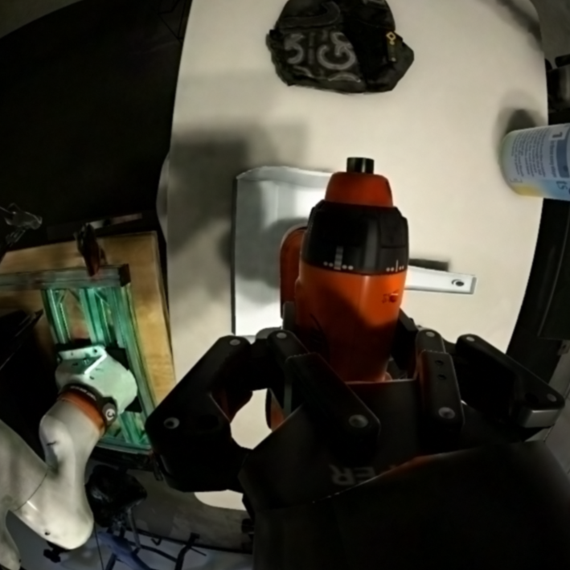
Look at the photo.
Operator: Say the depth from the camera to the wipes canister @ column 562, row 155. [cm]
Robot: 23.0
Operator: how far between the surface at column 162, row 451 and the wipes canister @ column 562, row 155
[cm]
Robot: 44.4
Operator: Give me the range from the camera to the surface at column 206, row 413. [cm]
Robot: 7.6
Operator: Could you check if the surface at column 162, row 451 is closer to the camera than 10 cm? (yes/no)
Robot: Yes
